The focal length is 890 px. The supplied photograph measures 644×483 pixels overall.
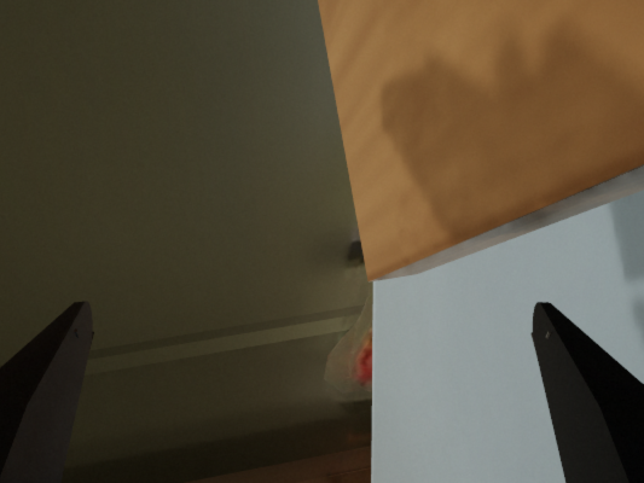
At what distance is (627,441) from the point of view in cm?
10.4

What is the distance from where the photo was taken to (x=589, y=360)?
12.0 centimetres

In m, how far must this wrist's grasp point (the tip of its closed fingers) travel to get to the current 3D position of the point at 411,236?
0.022

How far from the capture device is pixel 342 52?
0.182m

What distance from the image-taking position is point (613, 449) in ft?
0.339

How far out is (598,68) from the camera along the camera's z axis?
83mm

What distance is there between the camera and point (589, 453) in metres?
0.113

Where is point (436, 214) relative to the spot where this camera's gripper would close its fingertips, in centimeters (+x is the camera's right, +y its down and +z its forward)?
(1.9, -1.6, -0.9)

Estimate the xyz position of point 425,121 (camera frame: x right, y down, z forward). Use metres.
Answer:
(0.016, -0.018, 0.136)

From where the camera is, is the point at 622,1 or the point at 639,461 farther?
the point at 639,461

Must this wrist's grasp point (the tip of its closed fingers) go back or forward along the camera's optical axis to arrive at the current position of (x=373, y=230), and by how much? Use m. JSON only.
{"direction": "forward", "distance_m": 0.032}

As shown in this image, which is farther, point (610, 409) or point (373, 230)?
point (373, 230)

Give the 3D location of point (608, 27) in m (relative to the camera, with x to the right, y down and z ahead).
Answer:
(0.026, -0.019, 0.081)

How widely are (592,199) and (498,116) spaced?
1.6cm

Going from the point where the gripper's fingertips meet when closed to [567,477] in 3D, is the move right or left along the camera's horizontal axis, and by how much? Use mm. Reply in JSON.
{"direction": "right", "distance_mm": 35}

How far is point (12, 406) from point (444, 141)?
6.8 cm

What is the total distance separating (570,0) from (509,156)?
24 mm

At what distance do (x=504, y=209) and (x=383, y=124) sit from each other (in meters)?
0.053

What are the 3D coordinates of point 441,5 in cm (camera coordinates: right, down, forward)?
(1.6, -3.2, 12.2)

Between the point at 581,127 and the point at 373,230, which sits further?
the point at 373,230

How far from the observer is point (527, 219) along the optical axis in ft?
0.361

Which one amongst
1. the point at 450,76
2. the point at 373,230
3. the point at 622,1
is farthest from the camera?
the point at 373,230

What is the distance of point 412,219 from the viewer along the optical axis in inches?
5.93

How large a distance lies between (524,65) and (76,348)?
0.077 m

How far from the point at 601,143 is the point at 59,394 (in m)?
0.080

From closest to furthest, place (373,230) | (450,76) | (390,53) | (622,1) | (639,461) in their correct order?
1. (622,1)
2. (639,461)
3. (450,76)
4. (390,53)
5. (373,230)

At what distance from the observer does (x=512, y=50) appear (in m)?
0.101
